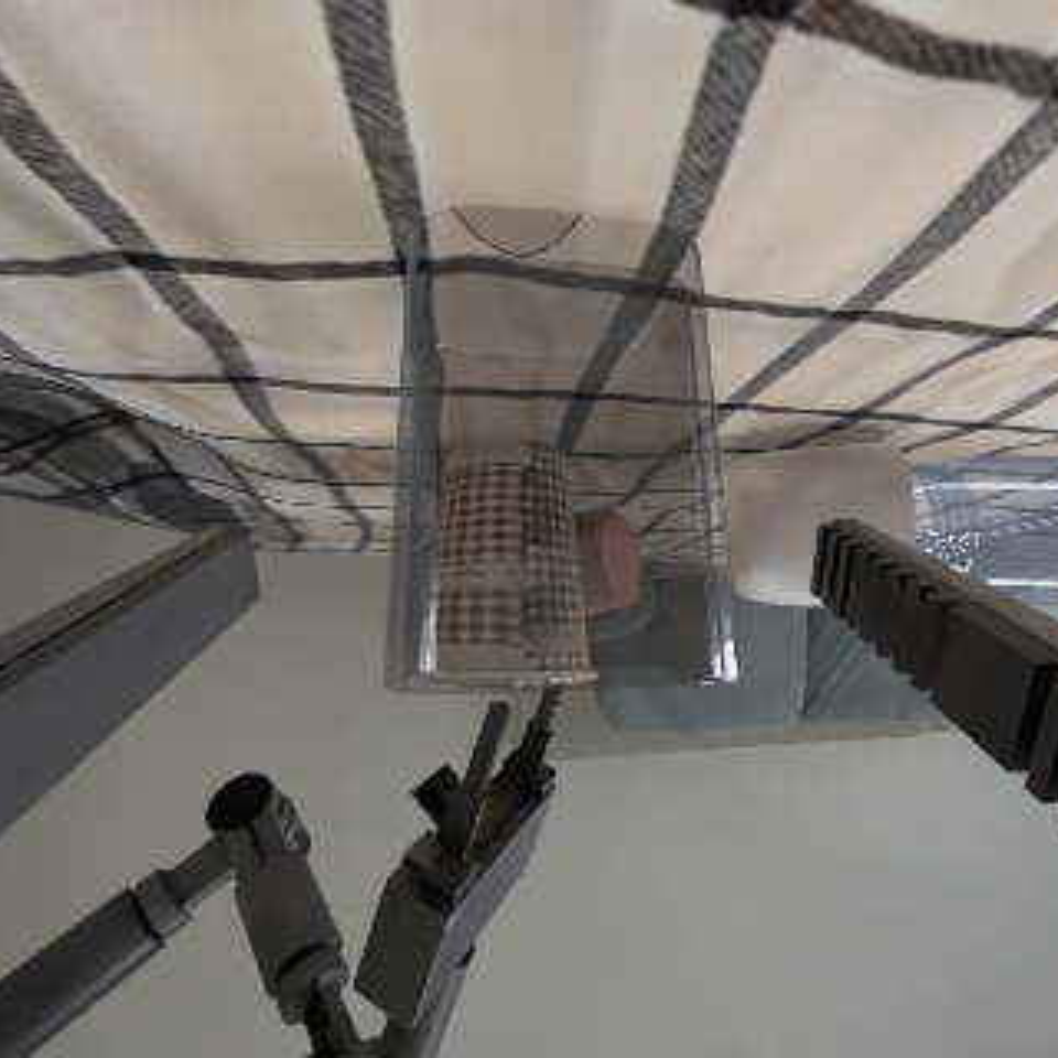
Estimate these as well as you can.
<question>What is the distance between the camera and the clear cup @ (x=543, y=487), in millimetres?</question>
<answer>~94 millimetres</answer>
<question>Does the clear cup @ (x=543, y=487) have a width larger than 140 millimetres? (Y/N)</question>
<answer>N</answer>
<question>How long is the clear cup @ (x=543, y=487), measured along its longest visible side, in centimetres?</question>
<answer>~8.2 centimetres</answer>
